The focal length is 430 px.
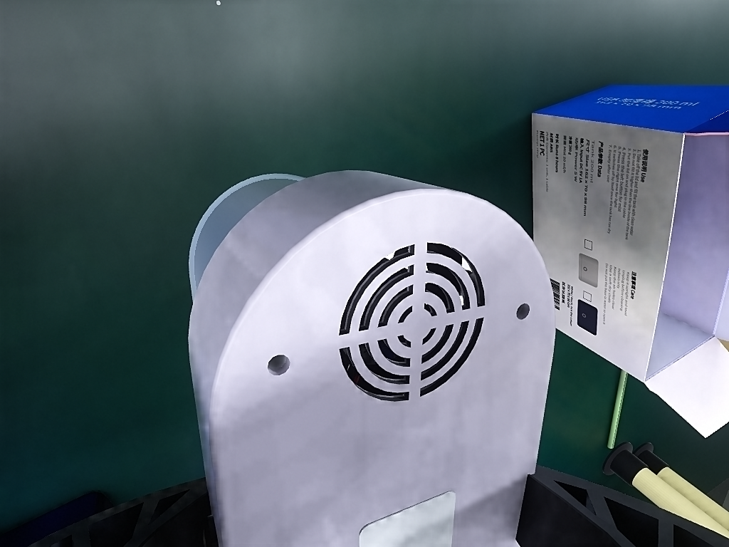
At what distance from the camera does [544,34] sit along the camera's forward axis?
27.4 centimetres

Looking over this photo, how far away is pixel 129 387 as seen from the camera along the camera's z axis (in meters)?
0.24

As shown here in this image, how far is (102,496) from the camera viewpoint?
26.0cm

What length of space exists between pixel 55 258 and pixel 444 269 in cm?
20.0

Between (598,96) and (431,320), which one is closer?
(431,320)

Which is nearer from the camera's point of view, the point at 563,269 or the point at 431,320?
the point at 431,320

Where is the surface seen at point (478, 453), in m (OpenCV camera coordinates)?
(0.023, 0.037, 0.089)

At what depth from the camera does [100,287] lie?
0.22m

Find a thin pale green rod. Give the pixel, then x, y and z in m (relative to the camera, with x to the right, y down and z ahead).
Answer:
[621,385], at (0.287, 0.125, 0.482)

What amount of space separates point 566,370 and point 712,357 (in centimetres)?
13.9

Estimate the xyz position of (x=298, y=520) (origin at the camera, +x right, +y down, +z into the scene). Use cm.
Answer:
(-1.1, 4.2, 7.3)

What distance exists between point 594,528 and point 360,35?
0.758 ft

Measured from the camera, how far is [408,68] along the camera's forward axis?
245mm

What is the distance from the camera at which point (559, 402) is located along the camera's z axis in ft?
1.48

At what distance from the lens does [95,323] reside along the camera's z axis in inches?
8.85

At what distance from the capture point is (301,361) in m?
0.07

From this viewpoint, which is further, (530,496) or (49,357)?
(49,357)

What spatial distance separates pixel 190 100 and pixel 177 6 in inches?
1.51
